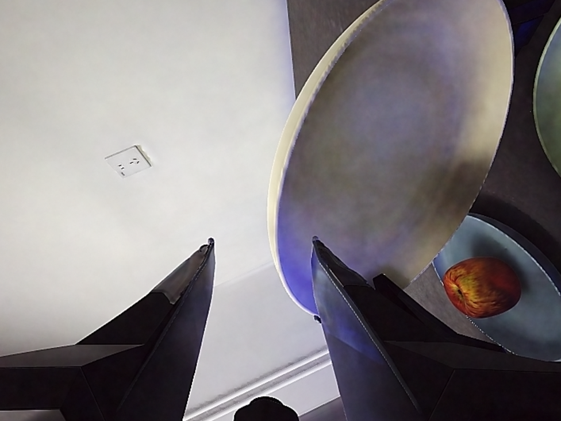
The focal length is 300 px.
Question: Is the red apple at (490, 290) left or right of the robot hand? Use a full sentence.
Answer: Compared with the jaws, the red apple at (490, 290) is off to the right.

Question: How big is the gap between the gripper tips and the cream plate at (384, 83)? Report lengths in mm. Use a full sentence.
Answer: The cream plate at (384, 83) sits 119 mm from the gripper's fingertips.

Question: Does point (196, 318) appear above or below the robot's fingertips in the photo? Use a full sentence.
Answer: Point (196, 318) appears below the robot's fingertips in the photo.

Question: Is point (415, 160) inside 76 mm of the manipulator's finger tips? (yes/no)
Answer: No

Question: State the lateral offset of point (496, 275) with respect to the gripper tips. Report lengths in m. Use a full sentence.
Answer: The left-right offset of point (496, 275) with respect to the end effector is 0.27 m right.

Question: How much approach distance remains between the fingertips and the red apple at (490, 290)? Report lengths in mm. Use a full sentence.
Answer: To be level with the red apple at (490, 290), the gripper must still advance 156 mm.

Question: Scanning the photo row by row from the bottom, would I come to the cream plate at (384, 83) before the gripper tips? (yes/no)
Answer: No.

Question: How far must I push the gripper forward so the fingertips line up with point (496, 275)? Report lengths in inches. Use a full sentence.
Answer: The fingertips would draw level with point (496, 275) after a forward move of 7 in.

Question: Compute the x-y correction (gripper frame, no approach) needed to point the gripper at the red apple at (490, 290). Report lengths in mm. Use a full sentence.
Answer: In the gripper's own frame, pointing the fingers straight at the red apple at (490, 290) calls for a shift of 260 mm right and 172 mm down.

